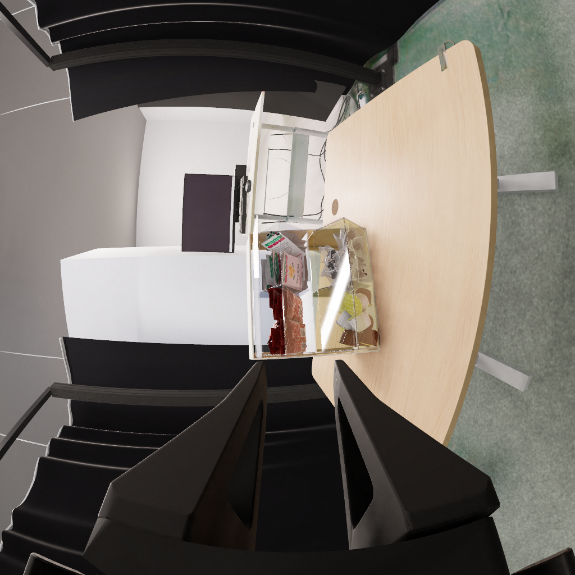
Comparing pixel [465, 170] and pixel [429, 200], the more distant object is pixel [429, 200].
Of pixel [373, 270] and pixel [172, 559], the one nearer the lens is pixel [172, 559].
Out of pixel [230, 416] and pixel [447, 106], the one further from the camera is pixel [447, 106].
